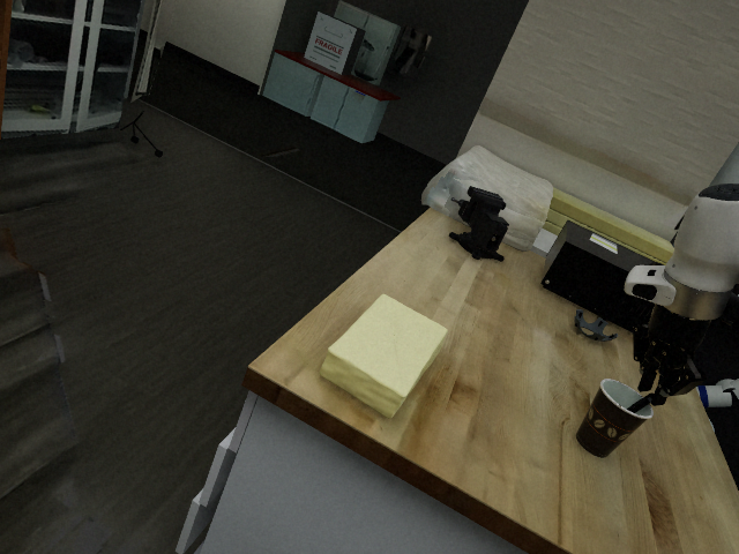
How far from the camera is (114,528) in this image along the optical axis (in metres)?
1.437

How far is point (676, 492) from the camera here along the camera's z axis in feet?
2.988

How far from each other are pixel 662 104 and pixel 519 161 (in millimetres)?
530

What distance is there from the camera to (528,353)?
45.14 inches

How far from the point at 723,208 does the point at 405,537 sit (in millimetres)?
627

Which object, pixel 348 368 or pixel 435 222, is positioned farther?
pixel 435 222

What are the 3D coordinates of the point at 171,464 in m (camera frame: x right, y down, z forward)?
(-0.596, 0.565, 1.666)

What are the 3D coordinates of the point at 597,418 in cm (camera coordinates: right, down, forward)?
(36.8, 22.8, 89.4)

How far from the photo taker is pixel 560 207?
79.08 inches

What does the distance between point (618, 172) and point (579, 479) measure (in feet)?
5.185

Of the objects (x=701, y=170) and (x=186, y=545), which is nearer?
(x=186, y=545)

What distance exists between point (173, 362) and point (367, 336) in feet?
4.589

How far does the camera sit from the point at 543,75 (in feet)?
6.855

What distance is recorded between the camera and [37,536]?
1.350 metres

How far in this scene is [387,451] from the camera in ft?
2.462

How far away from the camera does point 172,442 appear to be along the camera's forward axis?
1737mm

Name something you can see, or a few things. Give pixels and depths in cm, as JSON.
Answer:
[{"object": "dark grey ring bracket", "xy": [581, 322], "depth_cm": 138.7}, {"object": "pale yellow foam block", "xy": [390, 372], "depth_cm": 80.7}, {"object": "brown paper cup", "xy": [602, 413], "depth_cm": 88.6}, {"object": "black vise", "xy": [491, 230], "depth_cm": 149.0}]

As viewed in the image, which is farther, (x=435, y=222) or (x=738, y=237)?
(x=435, y=222)
